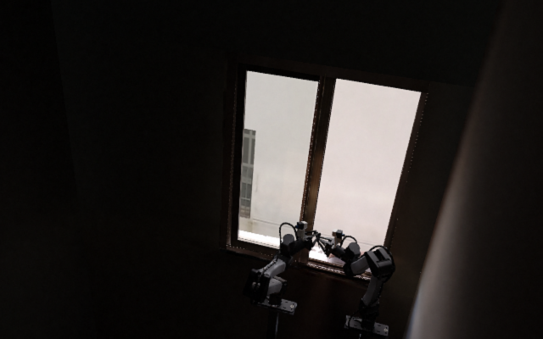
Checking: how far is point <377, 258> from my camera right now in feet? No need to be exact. 7 feet
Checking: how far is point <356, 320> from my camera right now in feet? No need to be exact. 8 feet
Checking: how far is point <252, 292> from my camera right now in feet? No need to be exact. 7 feet
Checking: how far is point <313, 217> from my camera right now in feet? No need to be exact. 8 feet
